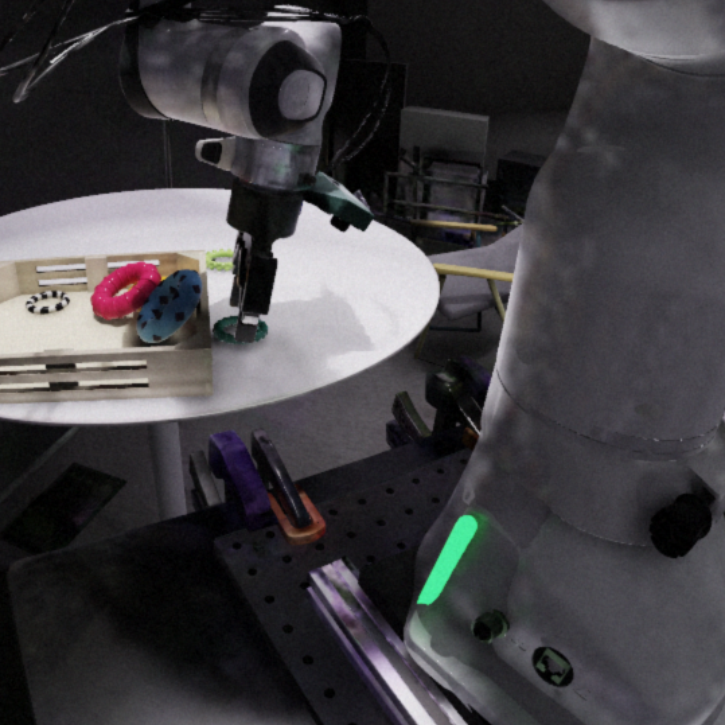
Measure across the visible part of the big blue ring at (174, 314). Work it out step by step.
Real span: about 9.6 cm
Edge pixels: (141, 339), (197, 272)
Span in pixels = sqrt((197 - 141)^2 + (339 - 272)^2) = 87 px
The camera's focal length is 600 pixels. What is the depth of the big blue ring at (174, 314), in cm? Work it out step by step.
Distance = focal length * real span / span in pixels = 600 * 9.6 / 87 = 66.2 cm
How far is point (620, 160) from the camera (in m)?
0.186
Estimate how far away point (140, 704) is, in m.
0.300
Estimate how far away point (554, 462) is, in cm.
21.6
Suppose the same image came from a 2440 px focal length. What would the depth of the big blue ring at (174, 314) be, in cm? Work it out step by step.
Distance = focal length * real span / span in pixels = 2440 * 9.6 / 87 = 269.2 cm
